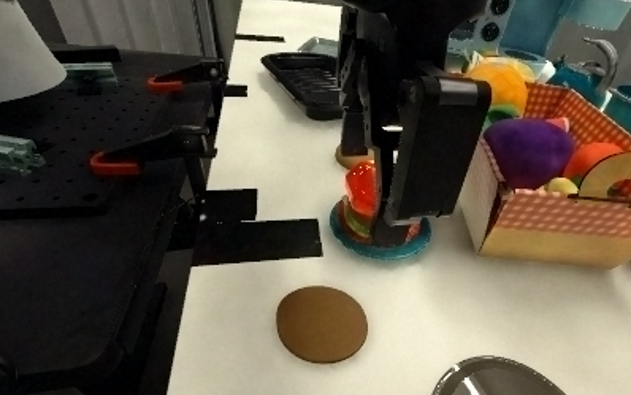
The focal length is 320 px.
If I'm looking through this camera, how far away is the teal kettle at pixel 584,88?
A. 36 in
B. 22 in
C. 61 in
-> B
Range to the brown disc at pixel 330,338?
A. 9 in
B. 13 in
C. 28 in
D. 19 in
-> A
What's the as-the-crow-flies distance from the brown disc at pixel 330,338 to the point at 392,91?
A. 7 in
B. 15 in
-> A
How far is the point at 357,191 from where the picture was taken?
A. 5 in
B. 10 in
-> B
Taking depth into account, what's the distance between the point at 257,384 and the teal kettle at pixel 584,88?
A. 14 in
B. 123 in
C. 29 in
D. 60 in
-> C
